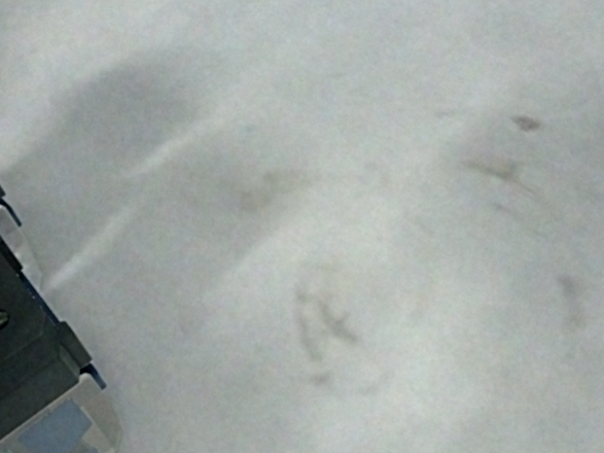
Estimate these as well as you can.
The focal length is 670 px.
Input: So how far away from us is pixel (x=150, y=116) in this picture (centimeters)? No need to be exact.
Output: Around 19 cm.
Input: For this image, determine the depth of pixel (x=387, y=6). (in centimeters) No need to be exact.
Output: Around 21 cm.
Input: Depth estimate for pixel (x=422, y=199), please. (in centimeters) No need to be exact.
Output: Around 16 cm.
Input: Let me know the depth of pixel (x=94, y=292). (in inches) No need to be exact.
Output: Around 6 in.
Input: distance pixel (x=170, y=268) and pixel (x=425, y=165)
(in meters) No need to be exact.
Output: Around 0.07 m.
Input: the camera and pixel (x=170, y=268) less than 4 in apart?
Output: No.
